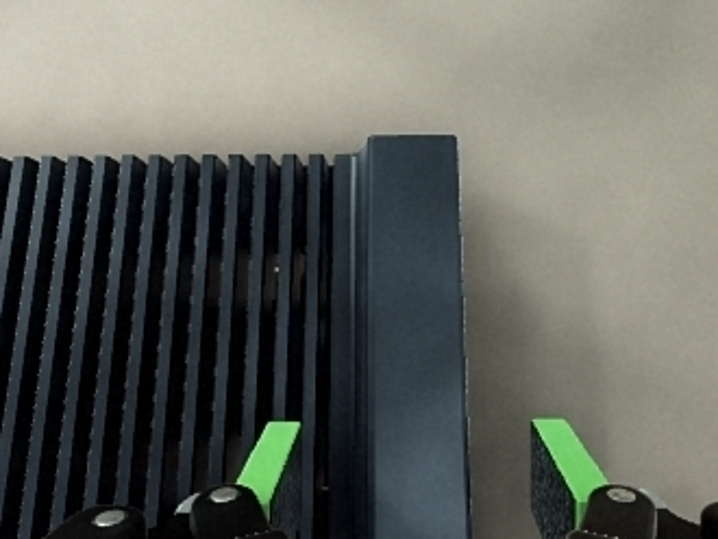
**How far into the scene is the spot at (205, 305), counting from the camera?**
0.194 m

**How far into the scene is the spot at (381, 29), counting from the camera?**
0.227 m

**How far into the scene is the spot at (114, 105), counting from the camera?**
0.229 m

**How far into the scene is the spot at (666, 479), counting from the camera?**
0.204 m

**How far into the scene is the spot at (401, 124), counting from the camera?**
0.222 m

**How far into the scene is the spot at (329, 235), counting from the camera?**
0.207 m

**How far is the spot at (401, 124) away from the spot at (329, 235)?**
0.048 m

